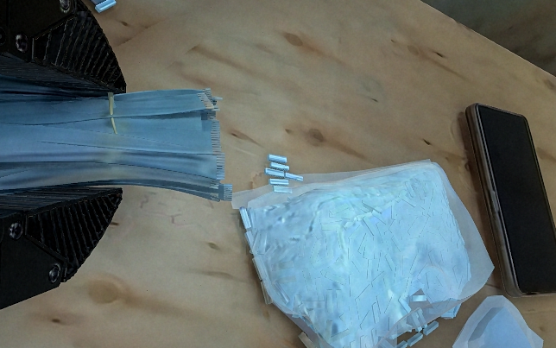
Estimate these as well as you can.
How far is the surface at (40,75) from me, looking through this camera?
About 15.2 cm
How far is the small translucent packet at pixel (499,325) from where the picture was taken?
About 33.6 cm
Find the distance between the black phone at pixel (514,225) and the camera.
About 38.6 cm
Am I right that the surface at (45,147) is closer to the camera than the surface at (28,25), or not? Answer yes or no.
No
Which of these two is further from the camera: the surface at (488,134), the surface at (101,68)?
The surface at (488,134)
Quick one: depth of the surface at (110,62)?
About 17.5 cm
